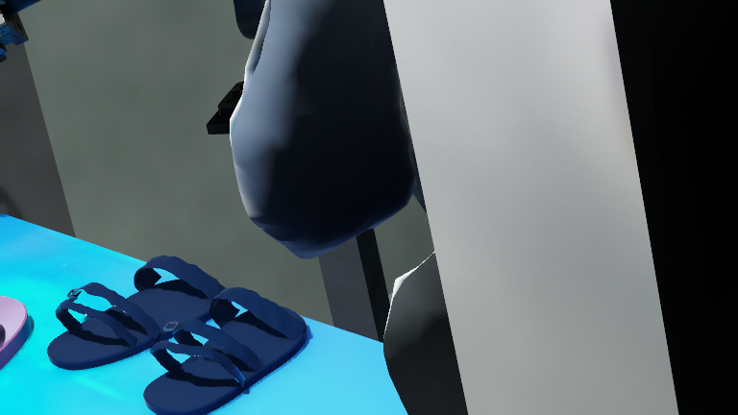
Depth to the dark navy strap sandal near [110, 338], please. The distance from the camera to the dark navy strap sandal near [110, 338] is 2.58 m.
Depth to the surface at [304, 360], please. The z-distance from the camera to the surface at [304, 360] is 2.49 m.
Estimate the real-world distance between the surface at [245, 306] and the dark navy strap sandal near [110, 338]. The distance from the surface at [245, 306] to the dark navy strap sandal near [110, 338] is 0.15 m.
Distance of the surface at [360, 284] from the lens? The distance from the camera to the surface at [360, 284] comes out to 3.05 m.
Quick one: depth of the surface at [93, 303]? The distance from the camera to the surface at [93, 303] is 2.68 m.
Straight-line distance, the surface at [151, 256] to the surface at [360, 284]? The straight-line distance between the surface at [151, 256] and the surface at [360, 284] is 0.97 m.
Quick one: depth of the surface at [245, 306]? Measured from the camera, the surface at [245, 306] is 2.52 m away.
